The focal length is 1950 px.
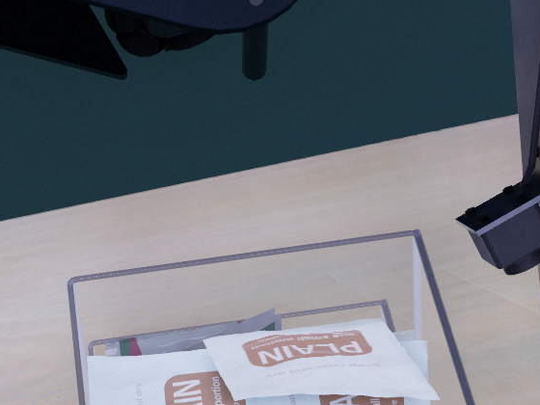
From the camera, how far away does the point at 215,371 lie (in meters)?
0.691

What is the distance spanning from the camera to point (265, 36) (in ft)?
4.947

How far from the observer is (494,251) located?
70.2 centimetres

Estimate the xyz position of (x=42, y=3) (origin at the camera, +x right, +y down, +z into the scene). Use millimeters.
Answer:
(-186, -163, 1594)

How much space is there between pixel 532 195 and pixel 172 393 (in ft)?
0.484

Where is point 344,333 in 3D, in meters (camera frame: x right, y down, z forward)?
(0.027, 0.047, 0.698)

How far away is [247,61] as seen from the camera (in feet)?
5.064

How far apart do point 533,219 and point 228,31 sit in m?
0.778

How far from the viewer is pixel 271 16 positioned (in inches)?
57.46

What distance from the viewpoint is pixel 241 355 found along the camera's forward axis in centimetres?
68.9

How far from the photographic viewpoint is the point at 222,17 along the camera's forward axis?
1458 mm

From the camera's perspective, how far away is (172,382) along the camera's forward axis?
68.9 centimetres

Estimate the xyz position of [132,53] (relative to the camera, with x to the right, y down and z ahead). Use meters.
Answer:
(-0.117, -0.127, 1.661)

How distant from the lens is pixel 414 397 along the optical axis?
66.4 centimetres
